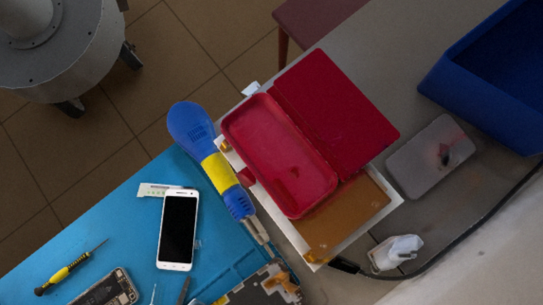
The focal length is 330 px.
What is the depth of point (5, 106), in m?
1.490
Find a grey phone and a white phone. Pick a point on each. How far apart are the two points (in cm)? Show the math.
Grey phone: pixel (421, 160), depth: about 49.8 cm
White phone: pixel (177, 251), depth: about 51.5 cm
Difference across the image: about 39.3 cm
Depth difference = 51.5 - 49.8 = 1.7 cm
Total distance = sqrt(difference across the image^2 + depth difference^2) = sqrt(39.3^2 + 1.7^2) = 39.3 cm
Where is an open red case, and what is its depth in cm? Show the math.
Position in the image: (285, 139)
Edges: (242, 183), (359, 89)
Size in the image = sqrt((359 - 242)^2 + (183 - 89)^2) = 150 px
Real size: about 19.7 cm
Depth = focal length * real size / size in the image = 330 * 19.7 / 150 = 43.3 cm
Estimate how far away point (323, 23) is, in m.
0.910
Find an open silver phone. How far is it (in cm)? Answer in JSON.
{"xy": [110, 287], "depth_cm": 51.8}
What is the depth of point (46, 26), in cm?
111.8
